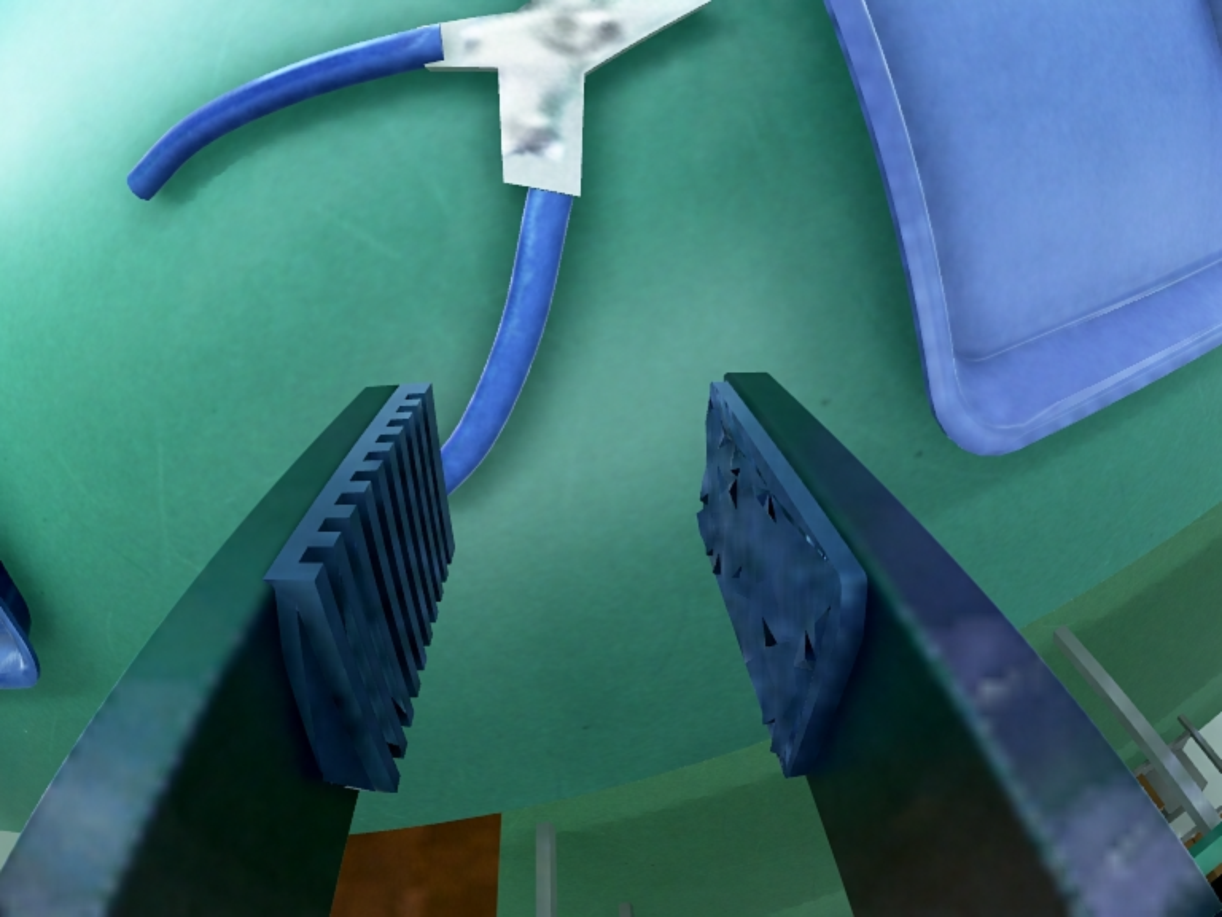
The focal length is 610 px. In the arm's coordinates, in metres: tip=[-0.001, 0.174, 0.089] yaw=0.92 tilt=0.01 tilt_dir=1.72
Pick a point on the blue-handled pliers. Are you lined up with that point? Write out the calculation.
Blue-handled pliers: at (529, 66)
Where the gripper would land: (566, 345)
Error right in the picture ≈ -0.006 m
Error up in the picture ≈ 0.061 m
Picture right, in the arm's axes = (cos(yaw), sin(yaw)) = (cos(0.92), sin(0.92)) = (0.606, 0.796)
Picture up, in the arm's axes = (-sin(yaw), cos(yaw)) = (-0.796, 0.606)
Move = error right · picture right + error up · picture up = -0.006 · (0.606, 0.796) + 0.061 · (-0.796, 0.606) = (-0.052, 0.032) m
Target = tip + move = (-0.001, 0.174) + (-0.052, 0.032) = (-0.053, 0.206) m
Length of the move = √((-0.052)² + 0.032²) = 0.061 m
Lined up (within 0.02 m)? 0.061 ≥ 0.02, so no
